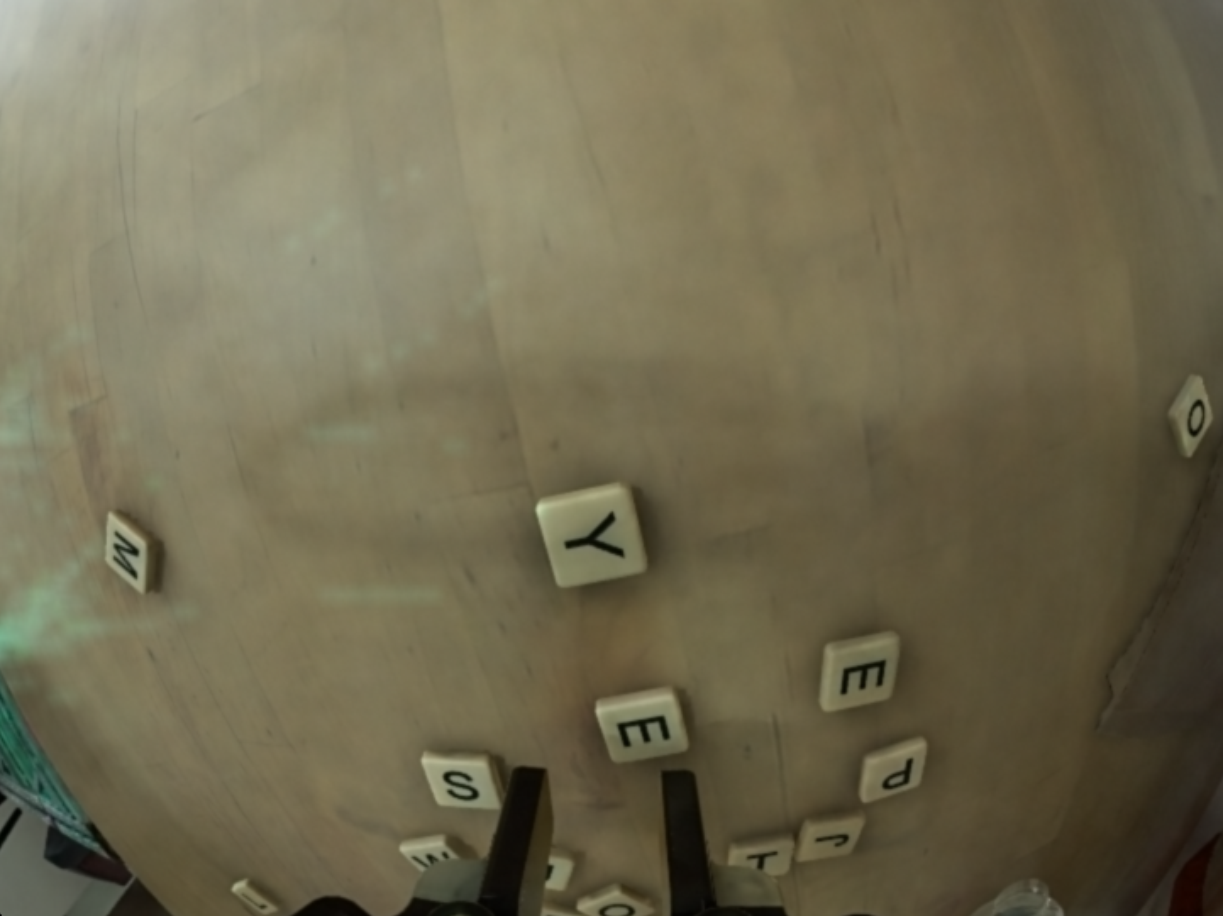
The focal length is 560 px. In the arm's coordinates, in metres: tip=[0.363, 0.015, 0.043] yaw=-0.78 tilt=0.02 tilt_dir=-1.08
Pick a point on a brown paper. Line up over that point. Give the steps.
Brown paper: at (1149, 684)
Spot straight below the gripper: (604, 740)
Error right in the picture ≈ 0.199 m
Error up in the picture ≈ -0.023 m (measured in the arm's xy plane; from this camera angle, the point appears above the landing spot)
Picture right, in the arm's axes = (cos(yaw), sin(yaw)) = (cos(-0.78), sin(-0.78)) = (0.711, -0.703)
Picture up, in the arm's axes = (-sin(yaw), cos(yaw)) = (0.703, 0.711)
Move = error right × picture right + error up × picture up = 0.199 × (0.711, -0.703) + (-0.023) × (0.703, 0.711) = (0.125, -0.156) m
New position = tip + move = (0.363, 0.015) + (0.125, -0.156) = (0.488, -0.141) m
Length of the move = √(0.125² + (-0.156)²) = 0.200 m
Lined up to begin with (within 0.02 m)? 0.200 ≥ 0.02, so no
